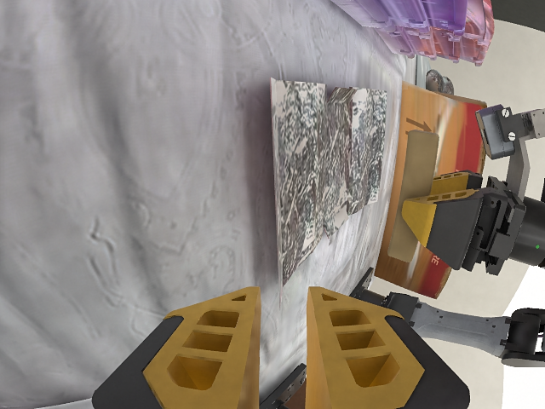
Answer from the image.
### Which has the lower depth value, the spot at pixel (260, 181) or the spot at pixel (109, 55)?
Options: the spot at pixel (109, 55) | the spot at pixel (260, 181)
the spot at pixel (109, 55)

### So how far away from us is the brown wooden block at pixel (423, 164) in this picture?
Options: 167 mm | 282 mm | 474 mm
167 mm

### Which sits in front relative to the camera, the spot at pixel (322, 20) or the spot at pixel (196, 118)?
Options: the spot at pixel (322, 20) | the spot at pixel (196, 118)
the spot at pixel (196, 118)

### For this image, determine the depth of the spot at pixel (246, 230).
Options: 575 mm | 161 mm | 304 mm
161 mm

### For this image, is the spot at pixel (302, 254) less than 400 mm away from the camera?
Options: Yes | No
Yes

